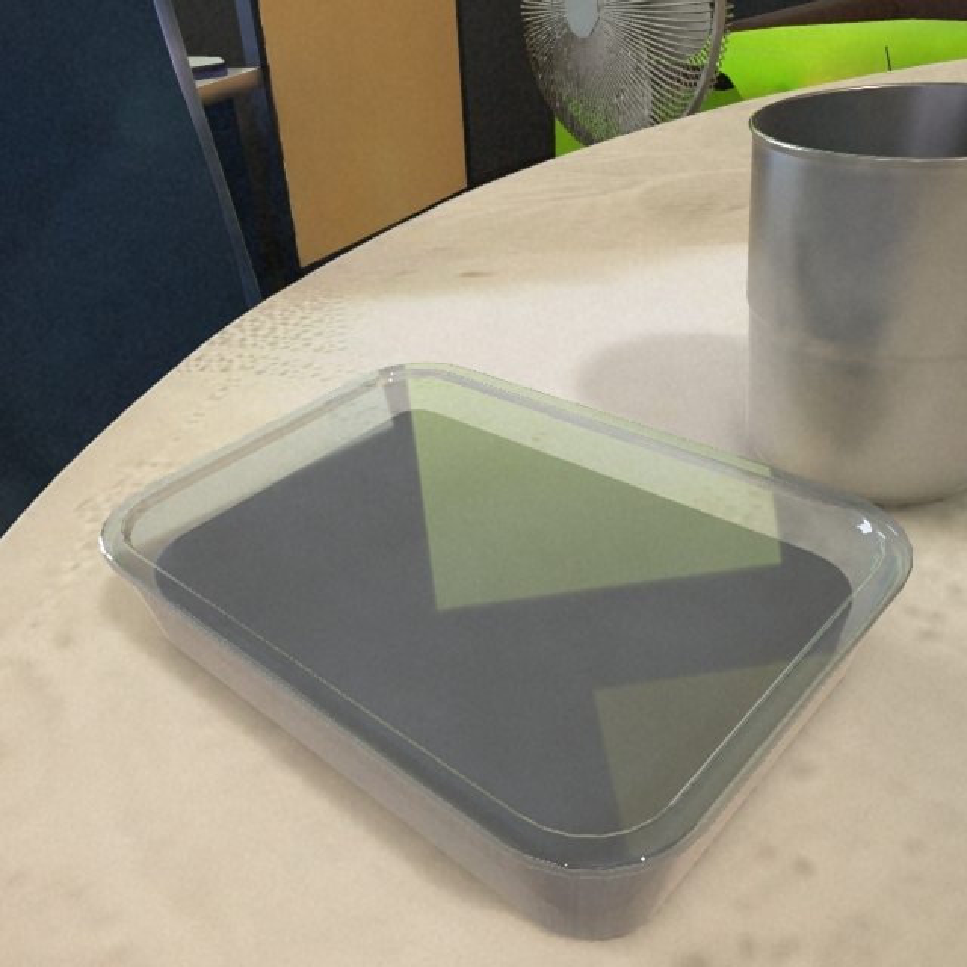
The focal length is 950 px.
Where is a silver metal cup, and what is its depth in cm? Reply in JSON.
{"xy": [908, 210], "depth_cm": 18.3}
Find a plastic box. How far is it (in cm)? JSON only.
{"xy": [642, 599], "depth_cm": 16.6}
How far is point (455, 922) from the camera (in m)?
0.146
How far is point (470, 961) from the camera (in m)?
0.141
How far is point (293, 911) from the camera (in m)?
0.150
